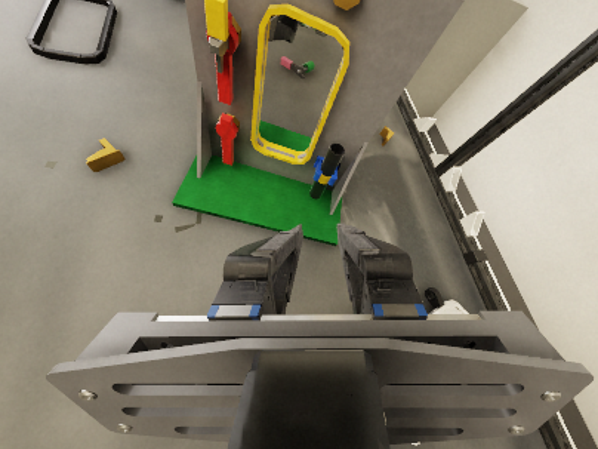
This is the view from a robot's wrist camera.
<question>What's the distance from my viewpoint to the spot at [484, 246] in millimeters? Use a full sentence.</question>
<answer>Measured from the camera, the spot at [484, 246] is 1321 mm away.</answer>
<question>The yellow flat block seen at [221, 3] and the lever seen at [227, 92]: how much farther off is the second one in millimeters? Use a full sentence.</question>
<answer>Taking the yellow flat block seen at [221, 3] as the reference, the lever seen at [227, 92] is farther away by 62 mm.</answer>
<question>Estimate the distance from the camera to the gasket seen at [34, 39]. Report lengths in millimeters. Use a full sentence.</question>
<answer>The depth at the gasket seen at [34, 39] is 325 mm.</answer>
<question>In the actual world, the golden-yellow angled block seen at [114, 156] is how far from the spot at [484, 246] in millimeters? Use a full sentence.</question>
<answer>The direct distance between the golden-yellow angled block seen at [114, 156] and the spot at [484, 246] works out to 1743 mm.</answer>
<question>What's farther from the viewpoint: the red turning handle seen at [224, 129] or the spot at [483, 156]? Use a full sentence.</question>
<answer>Measured from the camera, the farther of the red turning handle seen at [224, 129] and the spot at [483, 156] is the spot at [483, 156].</answer>
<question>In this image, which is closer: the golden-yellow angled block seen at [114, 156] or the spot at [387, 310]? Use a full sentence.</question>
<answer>In the depth comparison of the golden-yellow angled block seen at [114, 156] and the spot at [387, 310], the closer one is the spot at [387, 310].</answer>
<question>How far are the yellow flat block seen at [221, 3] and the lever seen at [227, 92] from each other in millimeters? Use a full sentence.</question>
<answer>distance from the yellow flat block seen at [221, 3] to the lever seen at [227, 92] is roughly 67 mm</answer>
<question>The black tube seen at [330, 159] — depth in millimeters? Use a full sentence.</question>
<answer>Looking through the camera, the black tube seen at [330, 159] is about 245 mm away.</answer>
